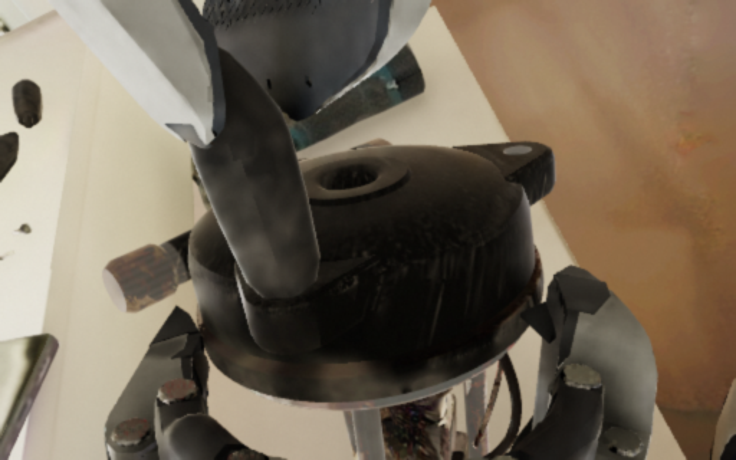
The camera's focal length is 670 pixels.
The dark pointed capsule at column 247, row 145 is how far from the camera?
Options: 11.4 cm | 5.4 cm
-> 11.4 cm
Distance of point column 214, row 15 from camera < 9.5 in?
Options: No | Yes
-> Yes
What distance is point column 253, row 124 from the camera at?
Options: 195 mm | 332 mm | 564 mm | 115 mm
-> 115 mm
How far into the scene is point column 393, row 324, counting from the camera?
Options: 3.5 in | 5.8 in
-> 5.8 in
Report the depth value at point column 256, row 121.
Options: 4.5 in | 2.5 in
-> 4.5 in
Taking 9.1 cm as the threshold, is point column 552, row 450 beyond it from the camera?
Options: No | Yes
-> Yes
